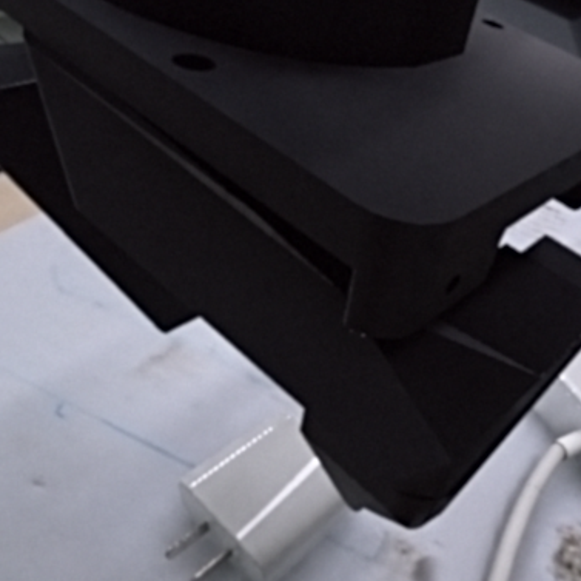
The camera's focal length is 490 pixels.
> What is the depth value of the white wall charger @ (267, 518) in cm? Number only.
15.8
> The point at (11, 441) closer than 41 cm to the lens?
Yes.
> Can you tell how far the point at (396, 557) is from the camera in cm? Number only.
17.3
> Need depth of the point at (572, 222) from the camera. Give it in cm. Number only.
38.5
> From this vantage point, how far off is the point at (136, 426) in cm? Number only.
21.9
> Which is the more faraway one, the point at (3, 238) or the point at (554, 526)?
point at (3, 238)
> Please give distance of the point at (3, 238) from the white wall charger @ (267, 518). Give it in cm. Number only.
22.9
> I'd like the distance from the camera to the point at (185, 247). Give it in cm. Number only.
6.7
